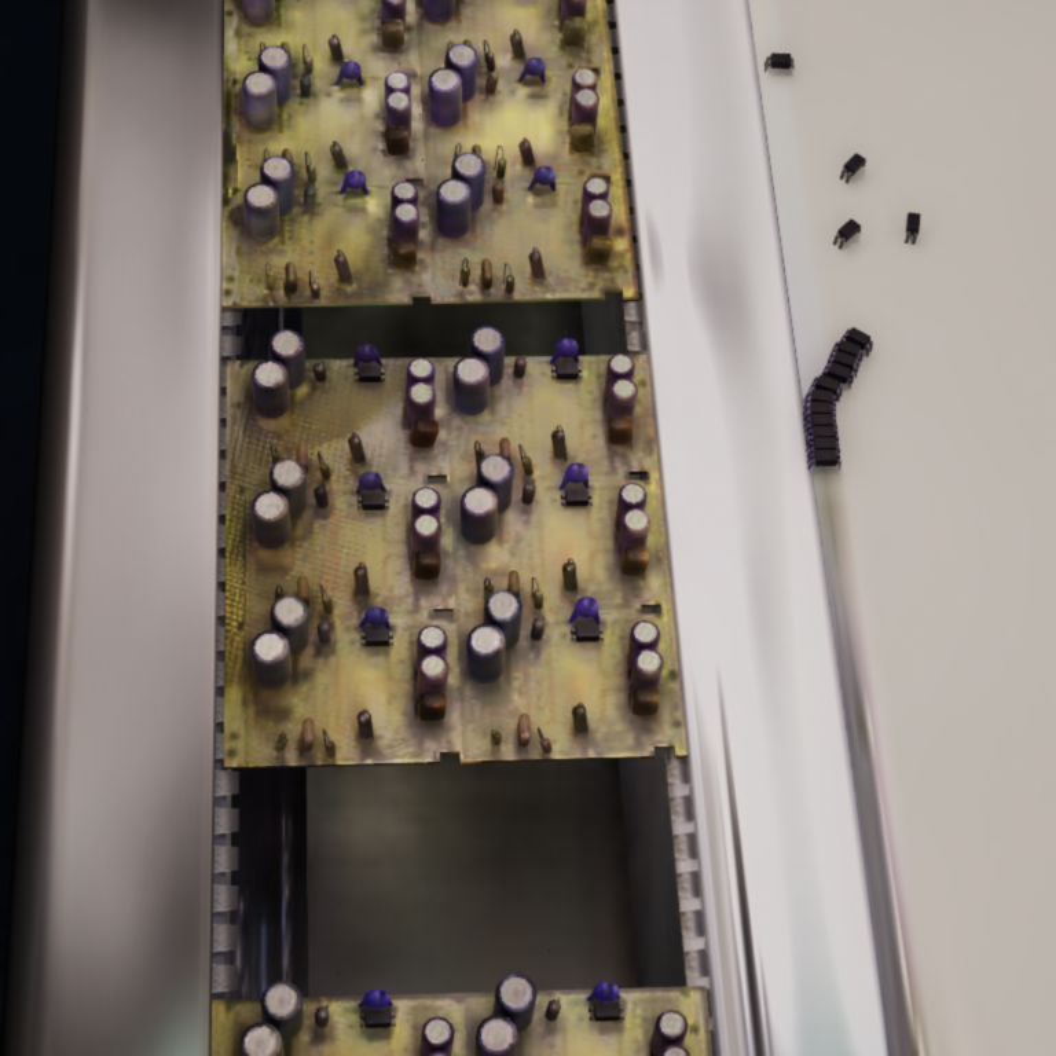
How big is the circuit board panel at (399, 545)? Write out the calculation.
Physical span ≈ 14.4 cm
Edges: (225, 550), (666, 539)
Span in pixels = sqrt((666 - 225)^2 + (550 - 539)^2) = 441 px
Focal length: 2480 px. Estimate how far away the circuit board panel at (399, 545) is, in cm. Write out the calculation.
Depth = focal length * physical span / span in pixels = 2480 * 14.4 / 441 = 81.0 cm
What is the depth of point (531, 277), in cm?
86.9
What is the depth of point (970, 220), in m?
0.89
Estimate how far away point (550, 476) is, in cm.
82.6
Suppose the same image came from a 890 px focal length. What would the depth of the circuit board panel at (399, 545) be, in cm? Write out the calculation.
Depth = focal length * physical span / span in pixels = 890 * 14.4 / 441 = 29.1 cm
